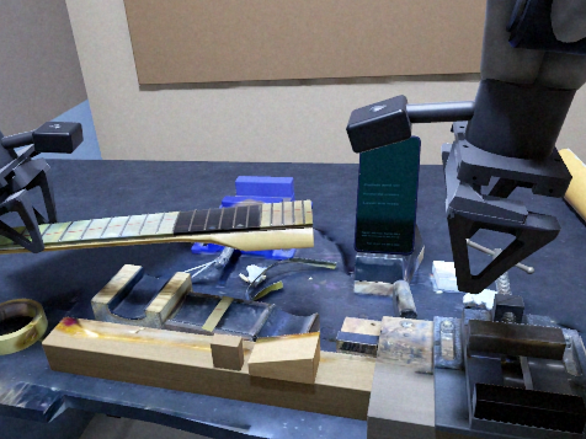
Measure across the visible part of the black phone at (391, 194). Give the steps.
Real size ≈ 7.3 cm
Opposite edges: (357, 192), (417, 196)
Apparent size = √((417 − 357)² + (196 − 192)²) = 60 px
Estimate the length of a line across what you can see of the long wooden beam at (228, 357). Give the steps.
Real size ≈ 37.0 cm
Opposite edges: (53, 330), (372, 381)
Apparent size = √((372 − 53)² + (381 − 330)²) = 323 px
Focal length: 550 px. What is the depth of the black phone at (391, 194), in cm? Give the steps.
Distance = focal length × real size / apparent size = 550 × 7.3 / 60 = 66.9 cm
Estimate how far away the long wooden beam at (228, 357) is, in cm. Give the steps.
Distance = focal length × real size / apparent size = 550 × 37.0 / 323 = 63.0 cm
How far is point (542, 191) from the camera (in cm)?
34.3
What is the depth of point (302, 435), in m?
0.537
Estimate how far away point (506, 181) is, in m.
0.438
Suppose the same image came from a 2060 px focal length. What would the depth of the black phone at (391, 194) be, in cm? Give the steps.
Distance = focal length × real size / apparent size = 2060 × 7.3 / 60 = 250.6 cm
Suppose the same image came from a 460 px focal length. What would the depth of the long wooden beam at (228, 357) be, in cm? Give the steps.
Distance = focal length × real size / apparent size = 460 × 37.0 / 323 = 52.7 cm
